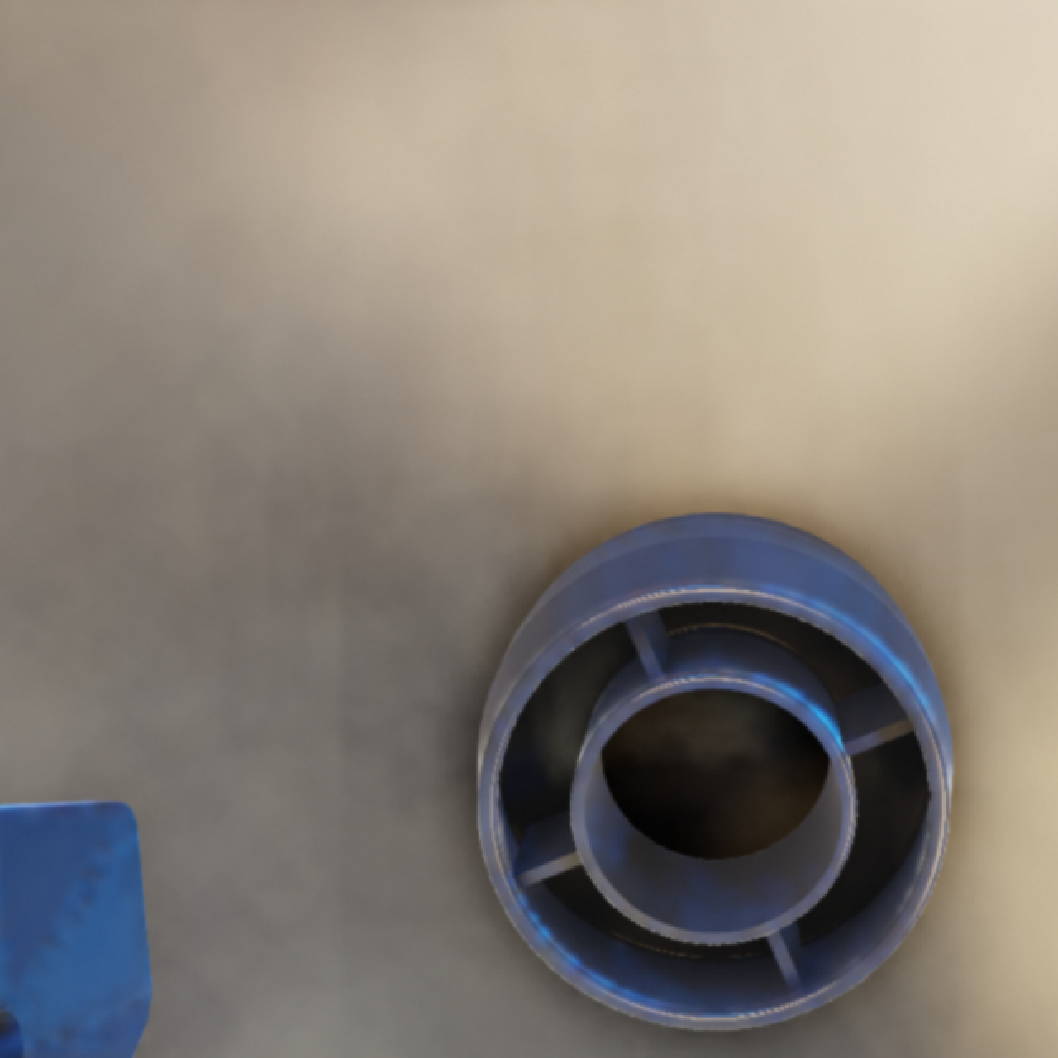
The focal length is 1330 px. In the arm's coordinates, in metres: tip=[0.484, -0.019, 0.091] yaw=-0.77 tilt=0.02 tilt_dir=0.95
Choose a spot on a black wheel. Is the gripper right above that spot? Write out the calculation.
Black wheel: at (701, 924)
Where the gripper would land: (711, 681)
Error right in the image ≈ -0.001 m
Error up in the image ≈ -0.015 m
Image right, in the arm's axes = (cos(yaw), sin(yaw)) = (cos(-0.77), sin(-0.77)) = (0.718, -0.696)
Image up, in the arm's axes = (-sin(yaw), cos(yaw)) = (0.696, 0.718)
Move = error right × image right + error up × image up = -0.001 × (0.718, -0.696) + (-0.015) × (0.696, 0.718) = (-0.011, -0.010) m
Target = tip + move = (0.484, -0.019) + (-0.011, -0.010) = (0.473, -0.029) m
Length of the move = √((-0.011)² + (-0.010)²) = 0.015 m
Lined up (within 0.02 m)? 0.015 < 0.02, so yes
